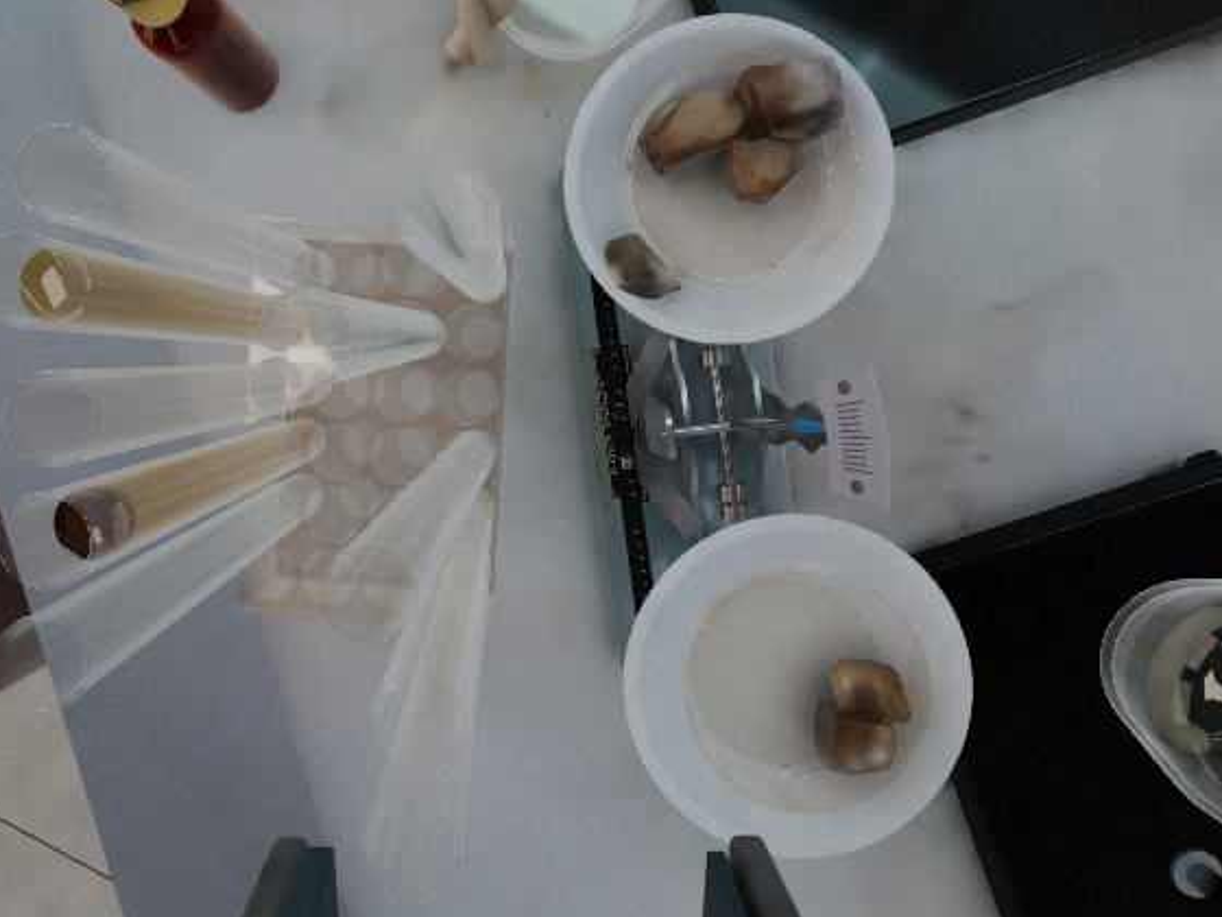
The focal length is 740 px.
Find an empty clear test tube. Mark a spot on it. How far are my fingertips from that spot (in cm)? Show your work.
Where the fingertips would meet: at (518, 916), depth: about 8.7 cm
Empty clear test tube: at (461, 212), depth: about 16.3 cm
Forward = object depth - fingertip depth = 16.3 - 8.7 = 7.6 cm
Right of the fingertips: about -1.1 cm
Down from the fingertips: about -10.0 cm
Total distance = sqrt(forward^2 + right^2 + down^2) = sqrt(7.6^2 + (-1.1)^2 + (-10.0)^2) = 12.6 cm
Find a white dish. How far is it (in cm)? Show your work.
Location: (786, 660)
Opposite edges: (711, 595), (895, 779)
Size in pixels = sqrt((895 - 711)^2 + (779 - 595)^2) = 260 px
Actual size: about 6.0 cm
Depth = focal length * actual size / size in pixels = 740 * 6.0 / 260 = 17.1 cm
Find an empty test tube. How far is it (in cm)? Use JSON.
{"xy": [70, 429], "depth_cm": 14.2}
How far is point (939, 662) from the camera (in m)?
0.178
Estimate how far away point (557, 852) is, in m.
0.287
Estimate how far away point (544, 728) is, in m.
0.287
